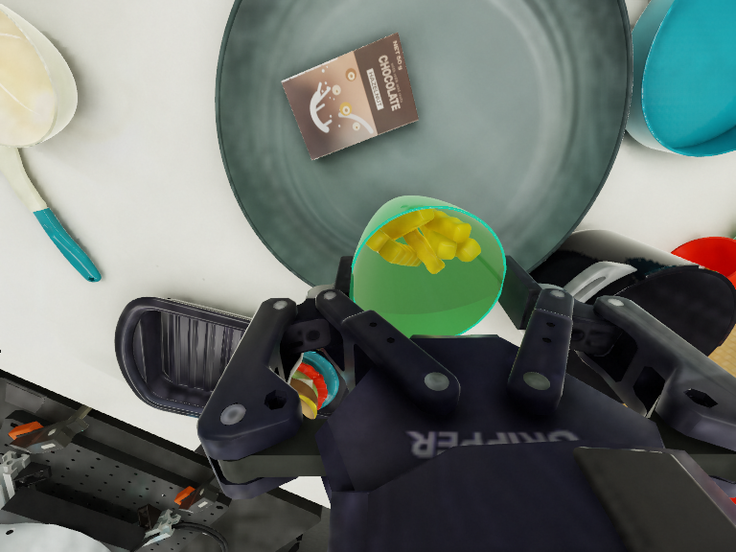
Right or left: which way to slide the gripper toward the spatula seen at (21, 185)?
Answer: left
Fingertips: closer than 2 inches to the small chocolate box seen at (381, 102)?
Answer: no
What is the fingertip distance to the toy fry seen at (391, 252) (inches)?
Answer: about 0.7 inches
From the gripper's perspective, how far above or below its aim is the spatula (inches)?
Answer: 1.0 inches up
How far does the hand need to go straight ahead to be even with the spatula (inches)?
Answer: about 3.4 inches
